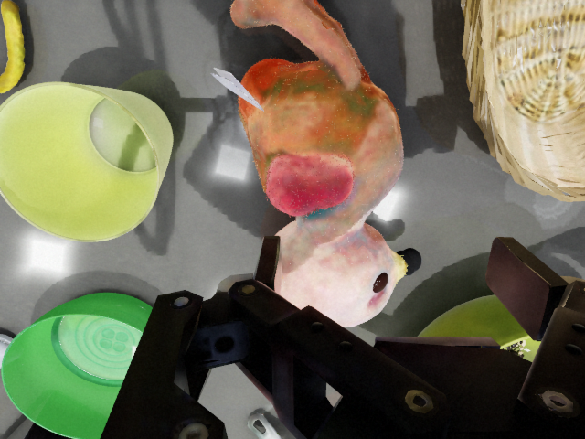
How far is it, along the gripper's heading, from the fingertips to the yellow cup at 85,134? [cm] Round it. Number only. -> 10
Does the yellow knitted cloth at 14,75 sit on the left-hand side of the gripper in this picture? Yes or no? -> Yes.
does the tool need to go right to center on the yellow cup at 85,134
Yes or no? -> No.
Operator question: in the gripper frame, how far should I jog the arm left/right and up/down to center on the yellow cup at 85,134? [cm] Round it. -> 17 left, 3 up
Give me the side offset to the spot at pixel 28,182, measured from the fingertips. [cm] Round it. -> 18 left
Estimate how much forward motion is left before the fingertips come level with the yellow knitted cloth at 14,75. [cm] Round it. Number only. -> 9
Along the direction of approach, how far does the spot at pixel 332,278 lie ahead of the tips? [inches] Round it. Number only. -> 2
